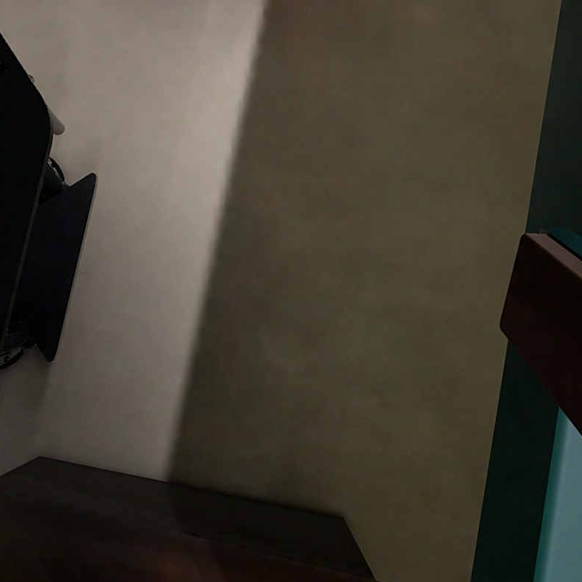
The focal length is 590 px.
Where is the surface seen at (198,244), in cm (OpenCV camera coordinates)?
(-15.2, -7.6, 95.6)

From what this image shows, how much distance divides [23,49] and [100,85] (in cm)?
14.3

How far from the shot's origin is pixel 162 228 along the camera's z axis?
95.4 centimetres

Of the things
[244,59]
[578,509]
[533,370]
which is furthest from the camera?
[244,59]

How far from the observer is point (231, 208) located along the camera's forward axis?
3.164ft

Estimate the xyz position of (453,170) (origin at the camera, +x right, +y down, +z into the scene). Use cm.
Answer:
(26.8, -20.0, 99.3)

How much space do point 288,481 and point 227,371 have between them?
19.8cm

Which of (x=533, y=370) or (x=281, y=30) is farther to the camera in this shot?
(x=281, y=30)

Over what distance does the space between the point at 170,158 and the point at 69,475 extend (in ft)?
1.694

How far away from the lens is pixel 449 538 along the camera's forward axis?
3.067 feet

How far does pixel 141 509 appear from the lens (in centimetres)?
75.1

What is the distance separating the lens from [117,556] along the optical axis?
1.645ft

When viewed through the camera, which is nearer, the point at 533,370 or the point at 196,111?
the point at 533,370

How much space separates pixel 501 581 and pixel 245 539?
1.828 feet

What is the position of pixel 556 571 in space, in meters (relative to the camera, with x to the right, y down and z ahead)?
(0.086, 0.091, 0.195)

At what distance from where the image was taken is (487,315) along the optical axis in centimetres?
97.3

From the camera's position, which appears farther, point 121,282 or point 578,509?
point 121,282

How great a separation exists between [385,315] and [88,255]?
491 millimetres

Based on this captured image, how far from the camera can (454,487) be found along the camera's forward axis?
3.094 ft

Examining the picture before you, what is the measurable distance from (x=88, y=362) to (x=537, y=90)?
2.846 ft

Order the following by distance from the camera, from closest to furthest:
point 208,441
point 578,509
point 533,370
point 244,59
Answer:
point 533,370, point 578,509, point 208,441, point 244,59

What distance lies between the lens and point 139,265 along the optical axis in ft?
3.105

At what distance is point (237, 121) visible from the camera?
979 mm
